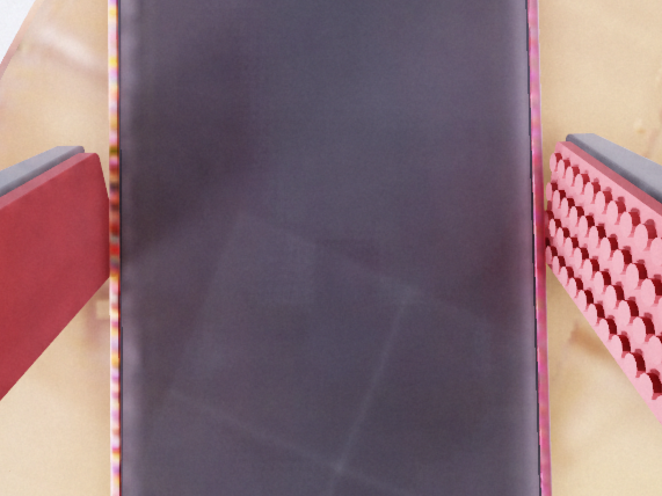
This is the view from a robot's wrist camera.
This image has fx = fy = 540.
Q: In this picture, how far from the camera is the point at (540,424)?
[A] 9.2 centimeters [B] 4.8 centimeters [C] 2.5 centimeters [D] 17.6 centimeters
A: [A]
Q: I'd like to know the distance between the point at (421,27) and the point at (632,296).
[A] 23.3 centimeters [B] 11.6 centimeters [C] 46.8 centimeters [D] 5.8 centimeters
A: [D]
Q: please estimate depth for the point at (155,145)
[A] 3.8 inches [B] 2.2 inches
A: [A]
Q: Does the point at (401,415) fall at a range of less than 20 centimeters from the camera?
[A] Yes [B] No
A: [A]
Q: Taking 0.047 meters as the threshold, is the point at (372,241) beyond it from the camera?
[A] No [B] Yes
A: [B]
